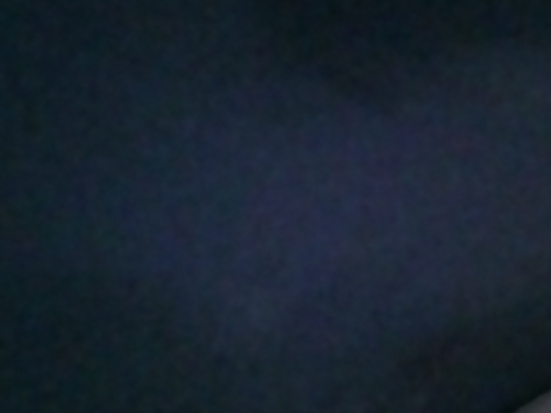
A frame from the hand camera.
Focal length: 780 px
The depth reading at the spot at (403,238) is 6 inches.
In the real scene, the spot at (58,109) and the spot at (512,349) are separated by 4 inches, point to point.
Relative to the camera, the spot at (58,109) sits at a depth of 6 inches.
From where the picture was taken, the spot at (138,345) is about 7 inches away.
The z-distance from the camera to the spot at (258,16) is 6 inches.
